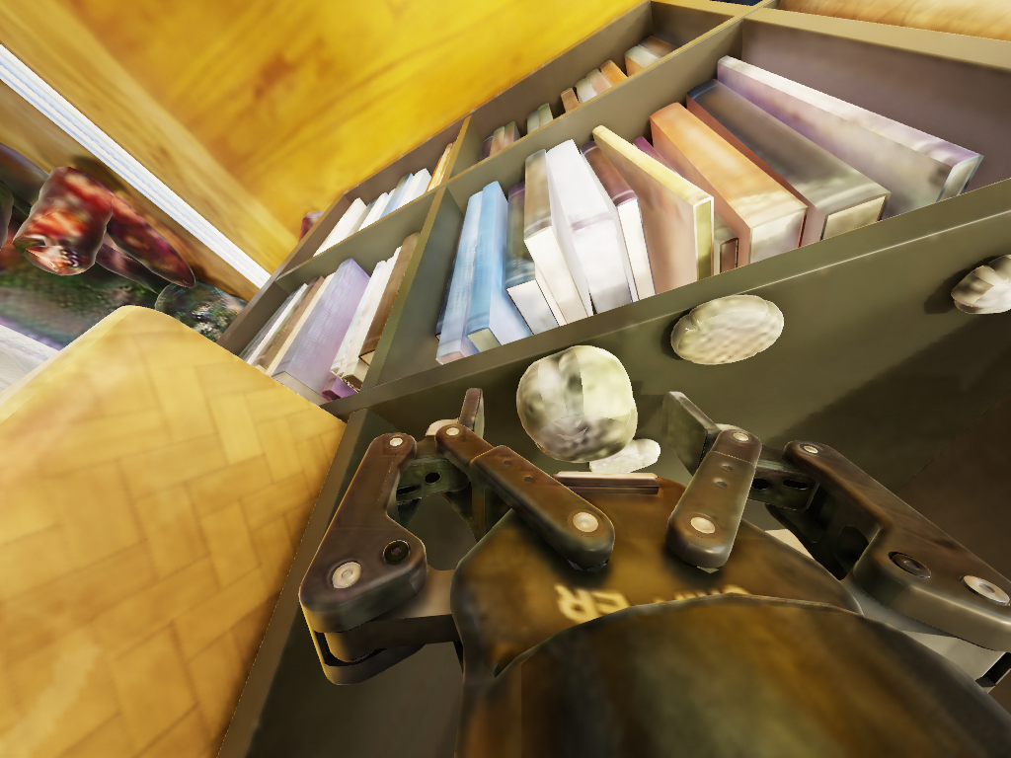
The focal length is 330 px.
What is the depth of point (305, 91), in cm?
66.3
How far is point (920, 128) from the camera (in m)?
0.182
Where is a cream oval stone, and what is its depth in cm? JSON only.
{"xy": [754, 318], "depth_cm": 12.8}
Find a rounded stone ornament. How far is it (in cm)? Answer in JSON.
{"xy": [577, 416], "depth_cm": 14.4}
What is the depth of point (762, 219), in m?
0.201
